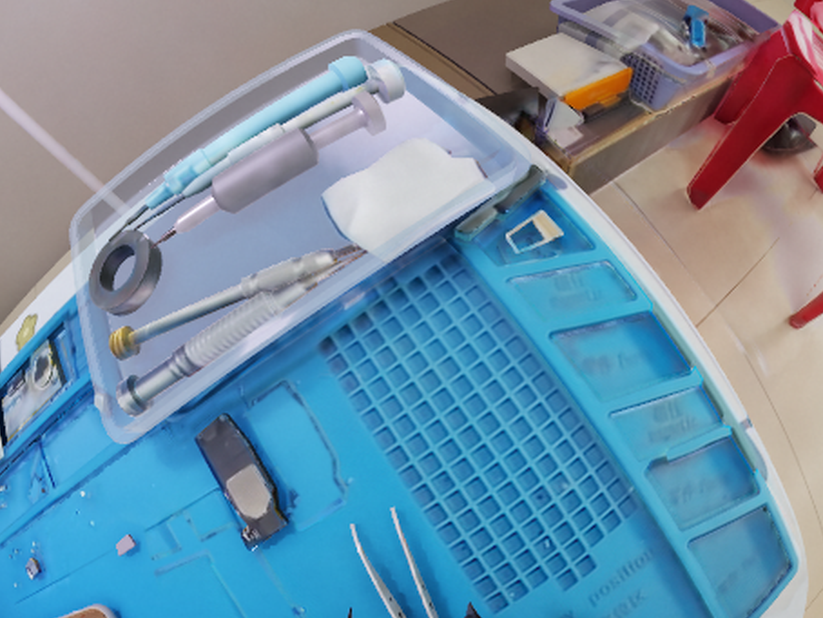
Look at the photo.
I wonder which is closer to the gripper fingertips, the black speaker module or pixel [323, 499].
Pixel [323, 499].

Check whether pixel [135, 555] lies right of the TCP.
Nope.

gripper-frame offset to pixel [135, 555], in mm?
Left 112 millimeters, down 37 millimeters and forward 65 millimeters.

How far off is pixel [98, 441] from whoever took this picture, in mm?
158 millimeters.

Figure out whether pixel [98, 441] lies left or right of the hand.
Left.

